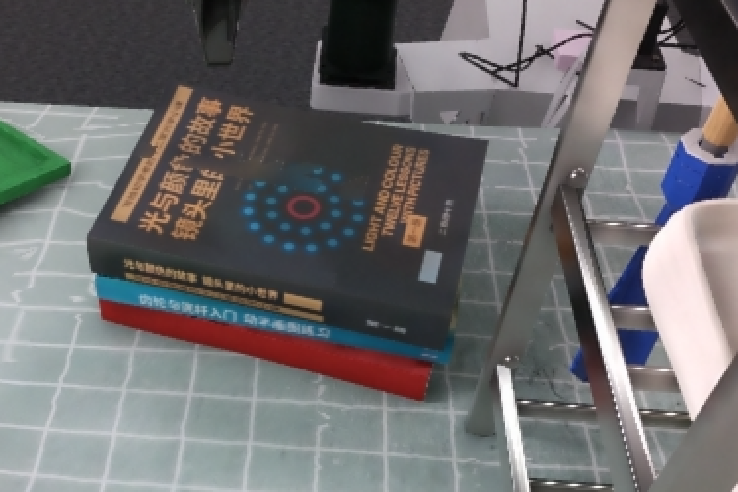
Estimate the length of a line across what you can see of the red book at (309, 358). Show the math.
Actual span ≈ 25.5 cm
Endpoints: (100, 320), (428, 381)
Span in the image = √((428 − 100)² + (381 − 320)²) = 334 px
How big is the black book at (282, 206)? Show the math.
Actual span ≈ 25.8 cm
Endpoints: (122, 173), (467, 246)
Span in the image = √((467 − 122)² + (246 − 173)²) = 353 px
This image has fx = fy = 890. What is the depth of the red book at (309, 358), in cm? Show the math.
Distance = focal length × actual span / span in the image = 890 × 25.5 / 334 = 67.9 cm
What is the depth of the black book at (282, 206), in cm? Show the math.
Distance = focal length × actual span / span in the image = 890 × 25.8 / 353 = 65.0 cm
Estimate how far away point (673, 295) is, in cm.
39.1
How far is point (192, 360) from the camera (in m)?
0.67
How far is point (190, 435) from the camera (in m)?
0.62
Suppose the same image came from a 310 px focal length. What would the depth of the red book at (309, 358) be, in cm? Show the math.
Distance = focal length × actual span / span in the image = 310 × 25.5 / 334 = 23.7 cm
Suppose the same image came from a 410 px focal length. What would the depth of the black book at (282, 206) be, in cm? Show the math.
Distance = focal length × actual span / span in the image = 410 × 25.8 / 353 = 30.0 cm
